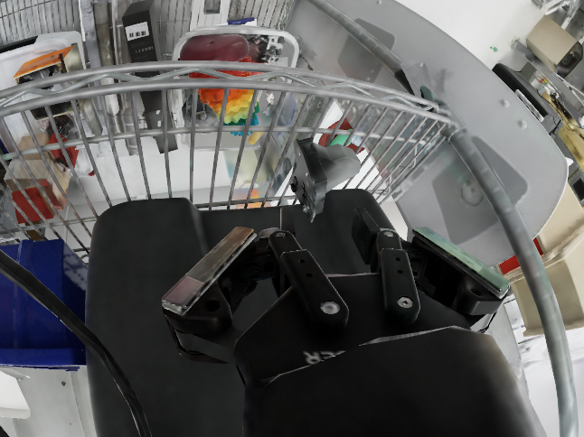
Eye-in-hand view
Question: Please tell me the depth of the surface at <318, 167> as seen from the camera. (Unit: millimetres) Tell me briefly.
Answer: Roughly 199 mm from the viewpoint.

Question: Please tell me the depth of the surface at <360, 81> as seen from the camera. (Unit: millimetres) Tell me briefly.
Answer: Roughly 199 mm from the viewpoint.

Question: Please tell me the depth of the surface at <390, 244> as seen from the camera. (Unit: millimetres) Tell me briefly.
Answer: Roughly 120 mm from the viewpoint.

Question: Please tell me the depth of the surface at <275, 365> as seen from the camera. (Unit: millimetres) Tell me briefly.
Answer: Roughly 64 mm from the viewpoint.

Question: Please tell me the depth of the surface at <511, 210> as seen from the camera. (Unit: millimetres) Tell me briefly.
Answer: Roughly 208 mm from the viewpoint.

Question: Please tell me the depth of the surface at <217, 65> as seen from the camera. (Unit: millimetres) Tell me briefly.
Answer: Roughly 149 mm from the viewpoint.

